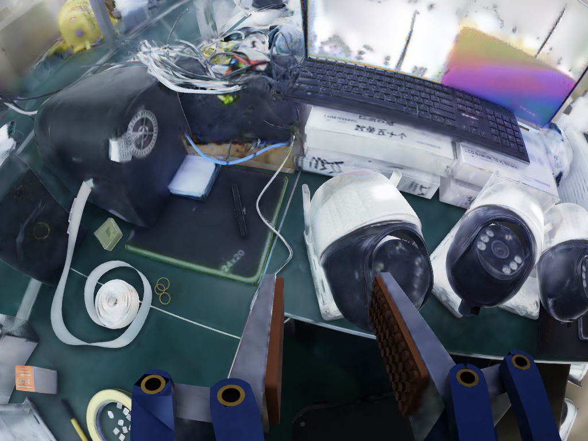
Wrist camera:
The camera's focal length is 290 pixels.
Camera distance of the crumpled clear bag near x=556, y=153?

roughly 382mm

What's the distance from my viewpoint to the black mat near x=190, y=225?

roughly 440mm

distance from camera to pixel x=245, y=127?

roughly 444mm

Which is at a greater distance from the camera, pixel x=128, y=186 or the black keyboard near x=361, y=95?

the black keyboard near x=361, y=95

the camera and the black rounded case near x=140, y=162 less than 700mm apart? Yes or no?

yes

